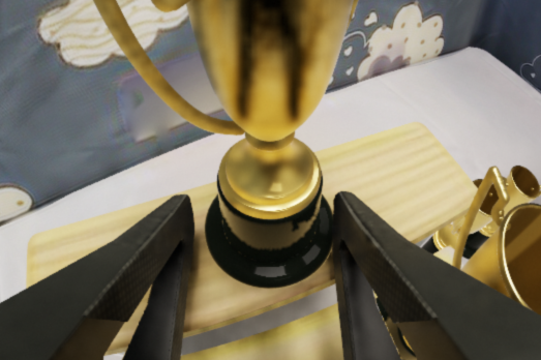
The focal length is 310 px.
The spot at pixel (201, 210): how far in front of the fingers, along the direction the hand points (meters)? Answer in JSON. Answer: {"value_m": 0.014}
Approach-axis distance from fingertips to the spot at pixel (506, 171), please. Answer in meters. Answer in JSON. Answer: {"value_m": 0.172}
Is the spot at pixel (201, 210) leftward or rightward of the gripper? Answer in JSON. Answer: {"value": "left"}
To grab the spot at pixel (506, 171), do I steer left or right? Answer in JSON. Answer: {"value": "right"}
